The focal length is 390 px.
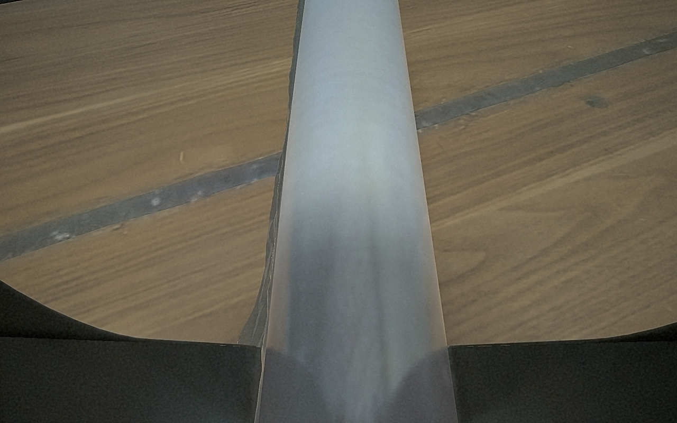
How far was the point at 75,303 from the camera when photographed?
0.643 ft

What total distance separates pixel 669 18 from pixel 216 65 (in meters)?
0.382

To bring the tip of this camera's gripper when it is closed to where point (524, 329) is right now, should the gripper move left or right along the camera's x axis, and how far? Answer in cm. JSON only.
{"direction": "right", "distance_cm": 8.7}

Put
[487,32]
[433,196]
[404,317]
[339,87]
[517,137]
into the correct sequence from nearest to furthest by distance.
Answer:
[404,317], [339,87], [433,196], [517,137], [487,32]

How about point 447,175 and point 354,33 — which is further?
point 447,175

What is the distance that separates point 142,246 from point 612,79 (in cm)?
34.0

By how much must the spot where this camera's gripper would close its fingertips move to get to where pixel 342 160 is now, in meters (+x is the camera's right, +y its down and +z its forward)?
(-0.001, -0.053, 0.004)

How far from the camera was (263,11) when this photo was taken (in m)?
0.340

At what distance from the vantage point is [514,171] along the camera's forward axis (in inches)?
9.58

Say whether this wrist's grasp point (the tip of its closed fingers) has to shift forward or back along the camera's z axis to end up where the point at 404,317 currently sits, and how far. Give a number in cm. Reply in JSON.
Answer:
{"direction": "back", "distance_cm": 1.7}

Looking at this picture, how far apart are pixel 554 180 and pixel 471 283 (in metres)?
0.092

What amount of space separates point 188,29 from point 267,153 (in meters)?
0.158

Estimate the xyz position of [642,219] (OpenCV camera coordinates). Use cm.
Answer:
(17.3, 0.4, 22.4)

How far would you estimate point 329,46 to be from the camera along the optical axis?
0.135 m

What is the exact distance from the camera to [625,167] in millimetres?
245

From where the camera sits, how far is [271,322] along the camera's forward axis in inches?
3.76

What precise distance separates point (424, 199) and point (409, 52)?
9.14 inches

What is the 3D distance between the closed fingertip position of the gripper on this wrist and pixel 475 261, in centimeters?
12.8

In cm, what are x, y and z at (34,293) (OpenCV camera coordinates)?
(-15.4, 4.1, 19.9)

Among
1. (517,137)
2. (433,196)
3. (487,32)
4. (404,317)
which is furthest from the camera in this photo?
(487,32)

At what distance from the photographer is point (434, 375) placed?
0.083 metres

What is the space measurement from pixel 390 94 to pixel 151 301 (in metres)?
0.155

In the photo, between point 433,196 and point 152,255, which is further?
point 433,196

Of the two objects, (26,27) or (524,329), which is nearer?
(524,329)

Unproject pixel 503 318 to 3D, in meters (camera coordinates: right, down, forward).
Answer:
(0.081, 0.052, 0.192)

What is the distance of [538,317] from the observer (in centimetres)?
19.2

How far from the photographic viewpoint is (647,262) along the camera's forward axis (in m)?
0.209
